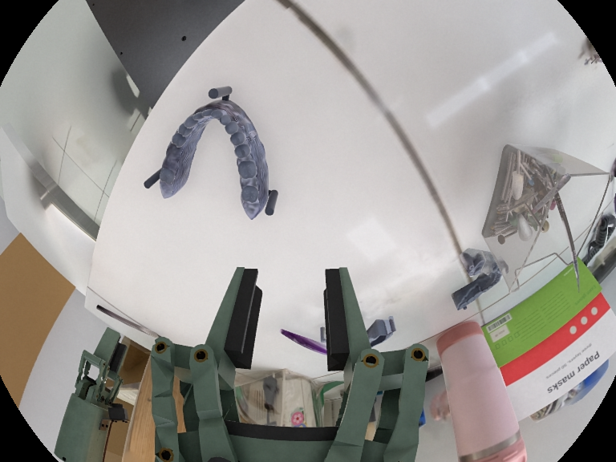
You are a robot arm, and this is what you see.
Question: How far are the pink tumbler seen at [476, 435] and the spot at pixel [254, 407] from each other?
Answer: around 0.335m

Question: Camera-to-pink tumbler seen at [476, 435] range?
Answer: around 0.146m

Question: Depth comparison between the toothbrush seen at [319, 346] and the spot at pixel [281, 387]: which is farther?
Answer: the spot at pixel [281, 387]

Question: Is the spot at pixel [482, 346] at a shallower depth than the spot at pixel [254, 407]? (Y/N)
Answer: Y

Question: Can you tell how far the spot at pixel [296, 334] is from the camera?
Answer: around 0.251m

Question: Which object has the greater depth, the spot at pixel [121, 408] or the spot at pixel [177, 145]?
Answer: the spot at pixel [121, 408]

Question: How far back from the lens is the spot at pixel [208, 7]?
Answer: around 0.299m

